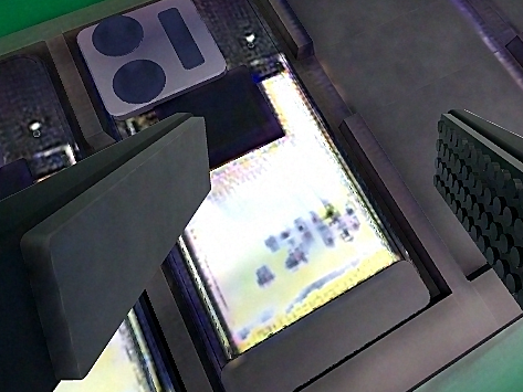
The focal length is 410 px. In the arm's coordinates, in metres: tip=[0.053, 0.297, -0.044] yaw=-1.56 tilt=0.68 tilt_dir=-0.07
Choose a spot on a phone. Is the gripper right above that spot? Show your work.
Phone: at (267, 257)
Where the gripper would land: (313, 192)
Offset right in the image ~ -0.017 m
Offset up in the image ~ -0.025 m
Image right, in the arm's axes = (cos(yaw), sin(yaw)) = (cos(-1.56), sin(-1.56)) = (0.011, -1.000)
Image up, in the arm's axes = (-sin(yaw), cos(yaw)) = (1.000, 0.011)
Move = offset right * image right + offset up * image up = -0.017 * (0.011, -1.000) + (-0.025) * (1.000, 0.011) = (-0.025, 0.017) m
Goal = tip + move = (0.053, 0.297) + (-0.025, 0.017) = (0.028, 0.314) m
Length of the move = sqrt((-0.025)**2 + 0.017**2) = 0.030 m
Lined up (within 0.02 m)? 0.030 >= 0.02, so no
